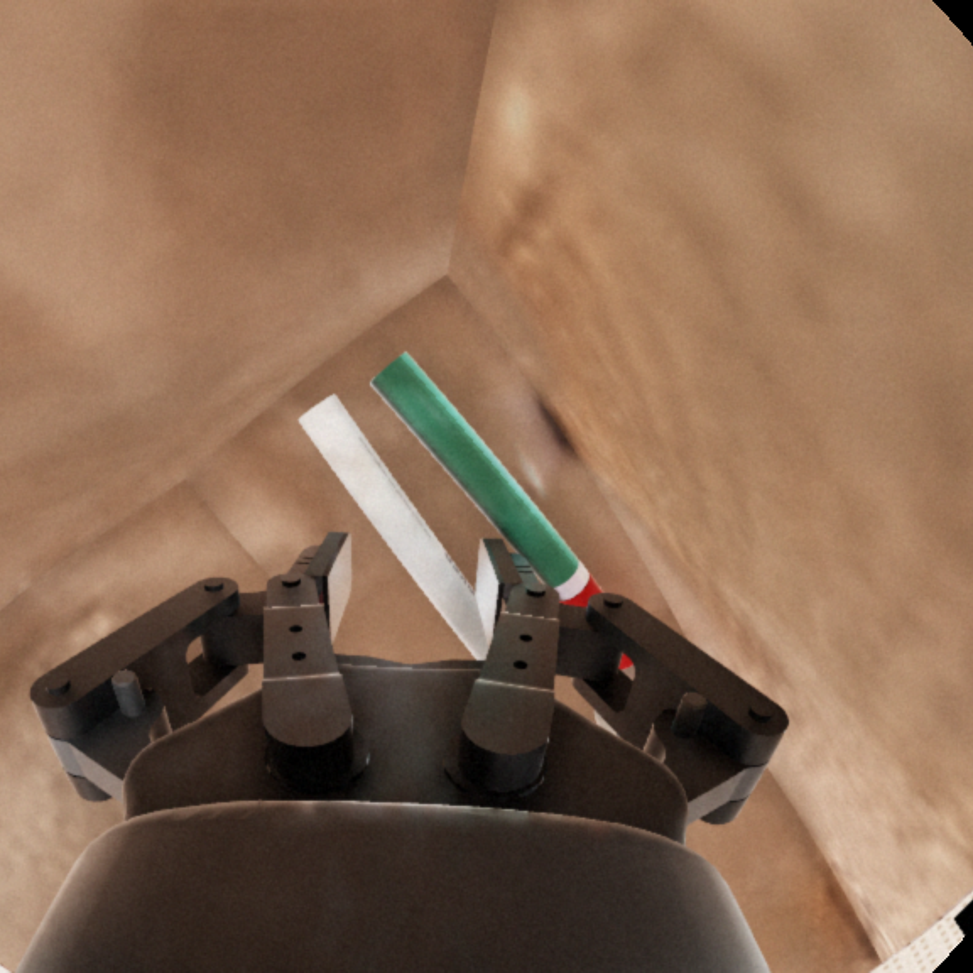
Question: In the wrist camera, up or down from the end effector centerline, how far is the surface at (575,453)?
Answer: up by 3.5 cm

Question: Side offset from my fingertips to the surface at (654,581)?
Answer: right by 9.4 cm

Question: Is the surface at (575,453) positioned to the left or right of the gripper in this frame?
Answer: right

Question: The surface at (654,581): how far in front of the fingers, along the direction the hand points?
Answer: roughly 1.6 cm

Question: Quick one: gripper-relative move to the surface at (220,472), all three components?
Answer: left by 7.1 cm / up by 2.8 cm / forward by 1.9 cm

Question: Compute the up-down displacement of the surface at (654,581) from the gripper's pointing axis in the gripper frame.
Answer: down by 1.6 cm

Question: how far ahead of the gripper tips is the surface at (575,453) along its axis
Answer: roughly 1.5 cm

